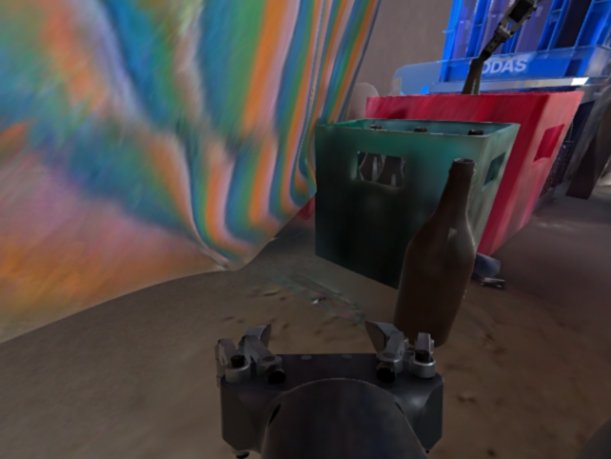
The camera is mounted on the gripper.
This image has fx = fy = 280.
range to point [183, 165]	26.6 cm.
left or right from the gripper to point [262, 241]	Left.
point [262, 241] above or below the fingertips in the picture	Above.
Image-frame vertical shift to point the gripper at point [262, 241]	Up.
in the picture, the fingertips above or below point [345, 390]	Above.
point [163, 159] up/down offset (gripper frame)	Up: 14.1 cm.
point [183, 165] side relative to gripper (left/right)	Left.
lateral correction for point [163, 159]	Left.
